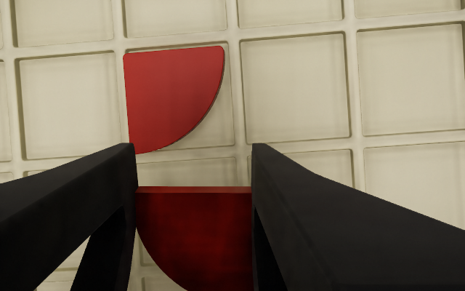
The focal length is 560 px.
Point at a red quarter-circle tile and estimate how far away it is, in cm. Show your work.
Pixel: (174, 105)
Edge pixels: (126, 104), (217, 96)
Apparent size = sqrt((217 - 126)^2 + (104 - 96)^2) = 91 px
Actual size: about 2.3 cm
Distance = focal length * actual size / apparent size = 560 * 2.3 / 91 = 14.2 cm
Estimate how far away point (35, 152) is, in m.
0.148
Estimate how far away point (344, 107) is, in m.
0.142
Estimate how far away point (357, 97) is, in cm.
13.9
